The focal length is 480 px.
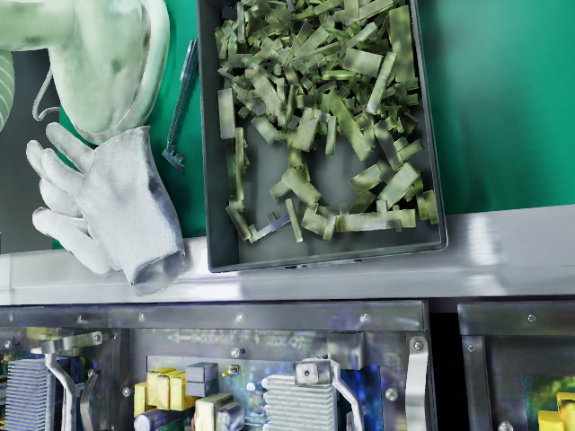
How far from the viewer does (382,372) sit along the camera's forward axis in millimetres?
348

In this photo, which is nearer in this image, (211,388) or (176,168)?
(211,388)

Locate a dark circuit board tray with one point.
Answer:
[216,327]

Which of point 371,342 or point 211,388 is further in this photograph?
point 211,388

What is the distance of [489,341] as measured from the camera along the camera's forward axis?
1.048 feet

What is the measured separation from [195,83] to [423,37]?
20.8 centimetres

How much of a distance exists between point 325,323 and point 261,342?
68mm

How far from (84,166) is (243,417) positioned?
0.270 m

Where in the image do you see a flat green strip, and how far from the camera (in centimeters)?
(343, 113), 34.7 centimeters

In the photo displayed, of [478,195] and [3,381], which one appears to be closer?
[478,195]

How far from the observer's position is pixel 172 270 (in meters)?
0.421

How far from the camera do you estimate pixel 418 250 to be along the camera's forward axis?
296mm

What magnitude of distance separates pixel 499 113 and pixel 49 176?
39.7 cm

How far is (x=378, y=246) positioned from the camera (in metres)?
0.342

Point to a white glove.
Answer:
(137, 233)

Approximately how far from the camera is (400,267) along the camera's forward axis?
33.7 cm

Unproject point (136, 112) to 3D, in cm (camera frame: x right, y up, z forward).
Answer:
(-14.2, 9.6, 44.5)

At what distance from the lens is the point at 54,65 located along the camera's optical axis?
44.2cm

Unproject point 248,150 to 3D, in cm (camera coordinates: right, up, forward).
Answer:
(-3.3, 5.5, 40.2)

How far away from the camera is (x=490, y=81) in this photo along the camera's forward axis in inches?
12.81
